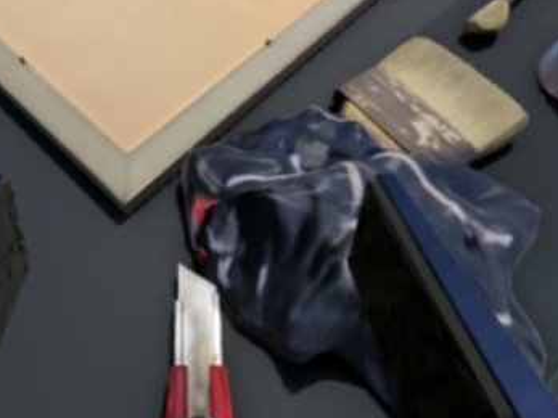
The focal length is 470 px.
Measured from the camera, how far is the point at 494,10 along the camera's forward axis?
12.32 inches

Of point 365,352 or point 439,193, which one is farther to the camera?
point 439,193

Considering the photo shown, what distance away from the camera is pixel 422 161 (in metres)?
0.242

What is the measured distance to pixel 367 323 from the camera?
19.9cm

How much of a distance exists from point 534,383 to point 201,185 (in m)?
0.171

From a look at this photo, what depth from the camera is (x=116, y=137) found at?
0.783 ft

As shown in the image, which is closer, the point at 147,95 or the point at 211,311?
the point at 211,311

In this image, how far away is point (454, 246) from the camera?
0.223m

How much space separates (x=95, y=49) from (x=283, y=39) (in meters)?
0.116

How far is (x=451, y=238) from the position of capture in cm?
22.3

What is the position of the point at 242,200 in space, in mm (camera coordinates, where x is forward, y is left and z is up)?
(200, 16, 5)

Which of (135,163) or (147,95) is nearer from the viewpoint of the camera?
(135,163)

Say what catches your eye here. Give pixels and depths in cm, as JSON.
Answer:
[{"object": "wide brush", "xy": [402, 97], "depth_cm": 27.4}, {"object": "small thin paintbrush", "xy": [496, 16], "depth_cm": 31.1}]

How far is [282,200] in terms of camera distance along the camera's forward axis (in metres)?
0.196

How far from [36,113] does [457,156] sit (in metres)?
0.224

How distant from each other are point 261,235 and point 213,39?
141 mm

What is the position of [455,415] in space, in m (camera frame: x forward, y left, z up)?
(0.076, -0.023, -0.028)

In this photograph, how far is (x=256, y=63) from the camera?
0.895 ft
